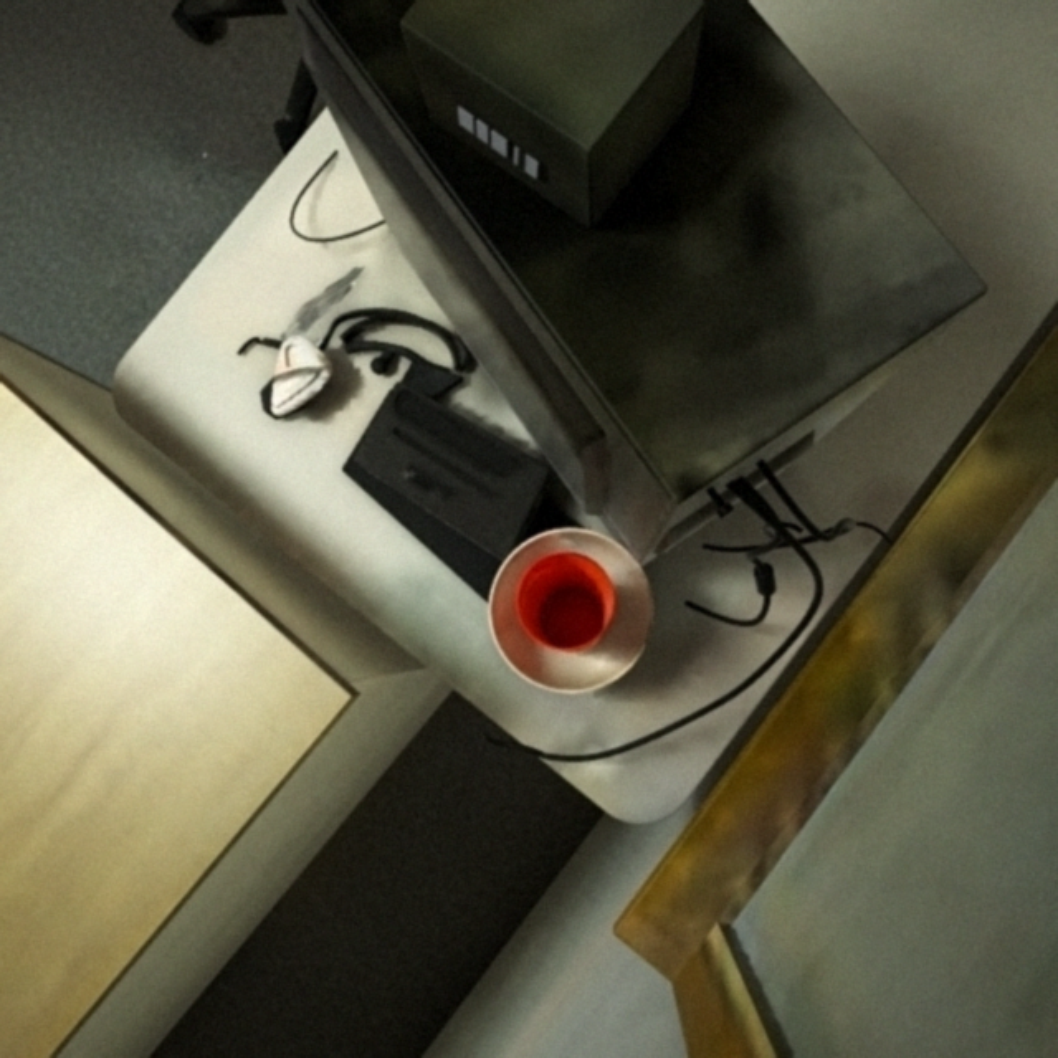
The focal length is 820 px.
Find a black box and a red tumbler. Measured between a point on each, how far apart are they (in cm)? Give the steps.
Black box: at (452, 458), depth ≈ 79.5 cm
Red tumbler: at (554, 612), depth ≈ 79.9 cm
Offset across the image ≈ 18.0 cm
Depth offset = 79.9 − 79.5 = 0.4 cm
Straight-line distance = √(offset across the image² + depth offset²) = √(18.0² + 0.4²) = 18.0 cm
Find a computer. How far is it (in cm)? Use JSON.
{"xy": [757, 190], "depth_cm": 43.0}
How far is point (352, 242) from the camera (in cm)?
89.7
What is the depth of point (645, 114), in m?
0.390
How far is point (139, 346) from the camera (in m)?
0.902
